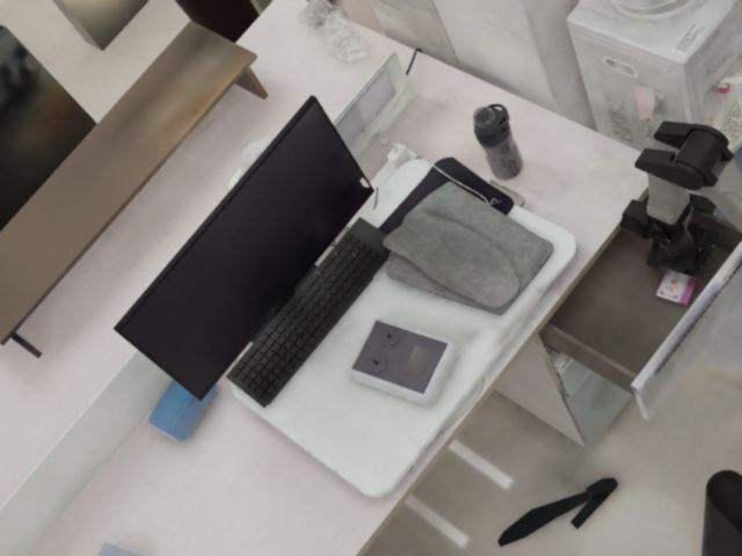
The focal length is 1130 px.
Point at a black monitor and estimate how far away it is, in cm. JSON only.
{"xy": [183, 328], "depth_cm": 211.4}
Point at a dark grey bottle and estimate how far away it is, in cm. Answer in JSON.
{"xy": [500, 156], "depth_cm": 232.7}
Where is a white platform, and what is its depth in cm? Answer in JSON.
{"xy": [333, 417], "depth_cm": 221.5}
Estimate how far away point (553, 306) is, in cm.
221.9
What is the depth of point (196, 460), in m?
2.358
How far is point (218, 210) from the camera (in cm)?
203.5
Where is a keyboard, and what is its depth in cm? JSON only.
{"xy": [255, 378], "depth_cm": 230.2}
